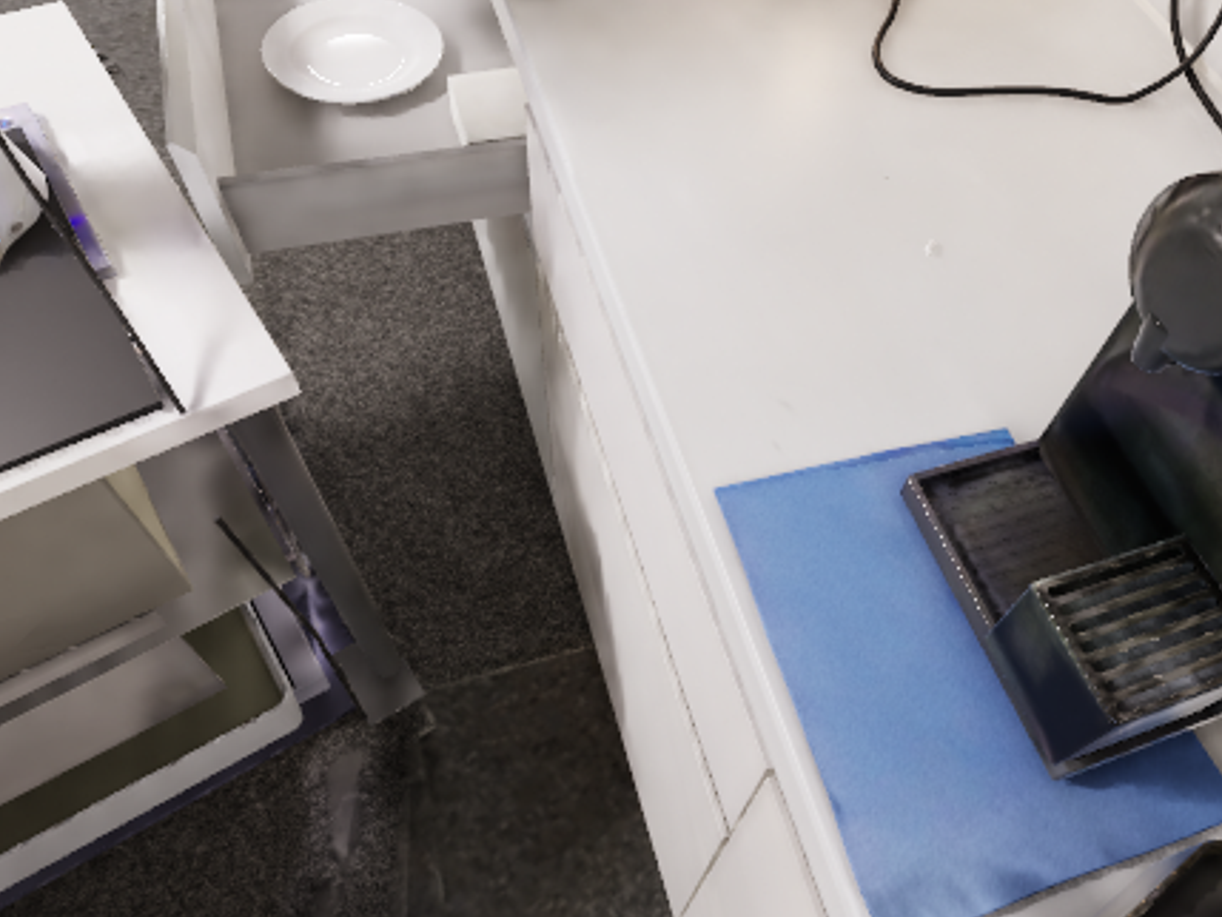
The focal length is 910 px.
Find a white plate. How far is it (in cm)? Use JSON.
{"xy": [337, 46], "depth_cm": 100.9}
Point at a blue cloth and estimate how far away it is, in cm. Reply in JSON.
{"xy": [858, 582], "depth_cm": 49.9}
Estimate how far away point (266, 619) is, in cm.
128.9
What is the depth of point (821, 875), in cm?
44.5
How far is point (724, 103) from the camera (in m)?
0.71
